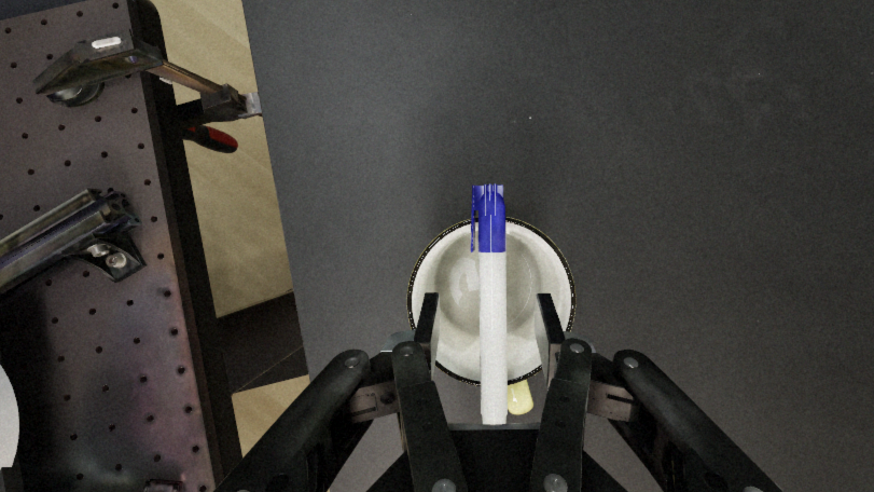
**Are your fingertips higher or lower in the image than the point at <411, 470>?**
higher

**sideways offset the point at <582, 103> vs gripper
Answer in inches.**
3.2 right

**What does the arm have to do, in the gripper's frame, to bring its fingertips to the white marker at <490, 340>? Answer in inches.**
0.1 right, 0.9 down, 0.3 forward

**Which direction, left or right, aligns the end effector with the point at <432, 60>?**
left

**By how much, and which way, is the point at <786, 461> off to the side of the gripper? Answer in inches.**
9.2 right

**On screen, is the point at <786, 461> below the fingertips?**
yes

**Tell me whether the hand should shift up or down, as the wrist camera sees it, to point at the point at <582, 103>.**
up

